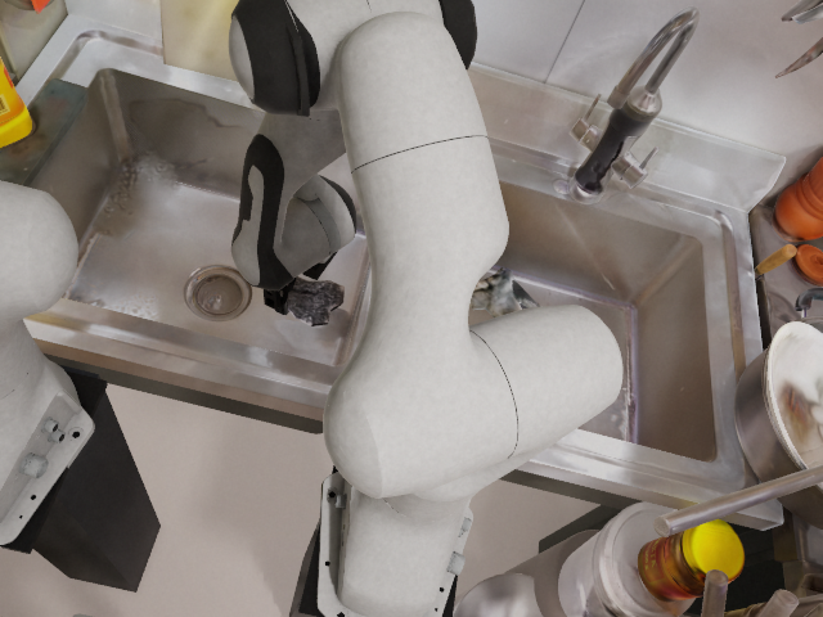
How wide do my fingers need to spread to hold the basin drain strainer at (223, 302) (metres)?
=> Around 0.085 meters.
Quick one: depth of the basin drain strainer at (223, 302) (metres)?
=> Around 1.232 meters.
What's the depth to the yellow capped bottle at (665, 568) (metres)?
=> Around 0.967 meters.
